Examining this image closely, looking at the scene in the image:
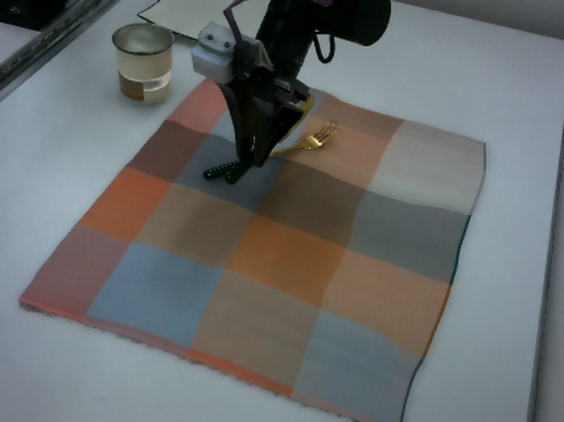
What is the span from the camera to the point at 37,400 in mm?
623

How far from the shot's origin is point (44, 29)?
1066 millimetres

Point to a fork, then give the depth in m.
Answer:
(315,143), 0.914 m

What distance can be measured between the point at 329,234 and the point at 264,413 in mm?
237

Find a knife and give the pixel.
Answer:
(243, 168)

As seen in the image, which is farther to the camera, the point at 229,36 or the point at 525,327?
the point at 525,327

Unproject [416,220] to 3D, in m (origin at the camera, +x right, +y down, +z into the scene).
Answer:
(0.154, 0.011, 0.832)

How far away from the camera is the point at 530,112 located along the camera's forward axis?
102.1cm

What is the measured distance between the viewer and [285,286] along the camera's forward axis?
29.15 inches

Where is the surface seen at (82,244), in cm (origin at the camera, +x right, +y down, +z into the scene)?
(-21.0, 3.5, 75.6)

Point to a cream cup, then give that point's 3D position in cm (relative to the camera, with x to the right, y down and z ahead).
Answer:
[138,85], at (-18.6, -16.3, 93.1)

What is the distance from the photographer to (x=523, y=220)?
852 mm

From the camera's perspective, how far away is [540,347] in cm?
74.0

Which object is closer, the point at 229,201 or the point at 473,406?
the point at 473,406

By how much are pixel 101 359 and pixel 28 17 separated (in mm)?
609

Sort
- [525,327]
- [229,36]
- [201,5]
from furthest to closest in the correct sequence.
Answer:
[201,5], [525,327], [229,36]

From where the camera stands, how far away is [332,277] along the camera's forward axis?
756 millimetres

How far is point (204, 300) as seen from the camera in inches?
28.28

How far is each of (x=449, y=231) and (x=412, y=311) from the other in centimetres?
13.4

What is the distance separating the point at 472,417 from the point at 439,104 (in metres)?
0.50
